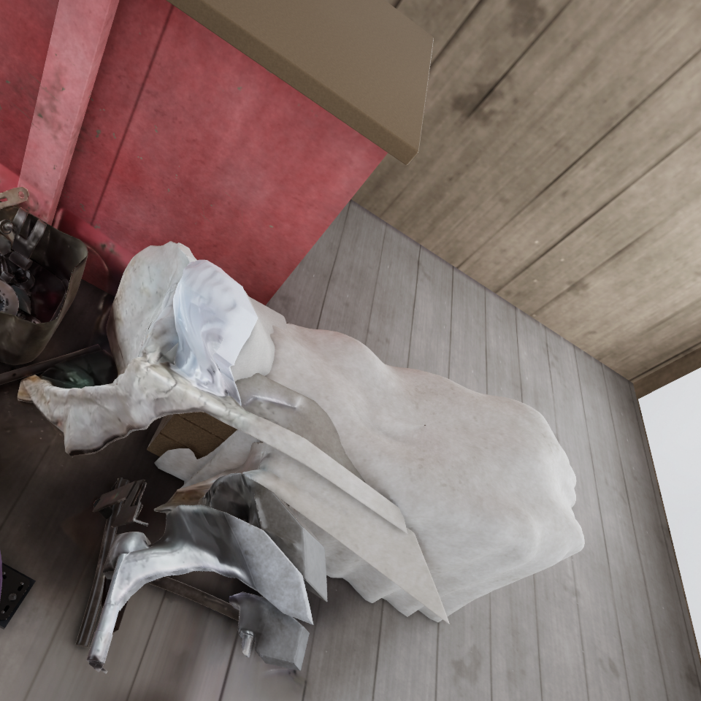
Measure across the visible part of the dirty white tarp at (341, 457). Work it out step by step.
Physical span ≈ 98.0 cm
Opposite edges: (111, 350), (561, 560)
Span in pixels = √((561 - 111)² + (560 - 350)²) = 497 px
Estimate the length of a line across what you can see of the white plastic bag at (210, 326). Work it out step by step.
Physical span ≈ 18.6 cm
Opposite edges: (200, 383), (222, 270)
Span in pixels = √((222 - 200)² + (383 - 270)²) = 115 px
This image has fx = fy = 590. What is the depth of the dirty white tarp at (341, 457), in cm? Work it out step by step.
Distance = focal length × physical span / span in pixels = 590 × 98.0 / 497 = 116.3 cm
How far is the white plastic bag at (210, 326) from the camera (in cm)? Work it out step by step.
Distance = focal length × physical span / span in pixels = 590 × 18.6 / 115 = 95.4 cm
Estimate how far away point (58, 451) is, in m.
1.146
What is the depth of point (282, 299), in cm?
169.7
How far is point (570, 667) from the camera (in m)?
1.507
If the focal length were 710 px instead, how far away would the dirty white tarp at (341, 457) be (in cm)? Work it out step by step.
Distance = focal length × physical span / span in pixels = 710 × 98.0 / 497 = 140.0 cm
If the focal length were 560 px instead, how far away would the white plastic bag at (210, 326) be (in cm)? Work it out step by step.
Distance = focal length × physical span / span in pixels = 560 × 18.6 / 115 = 90.6 cm
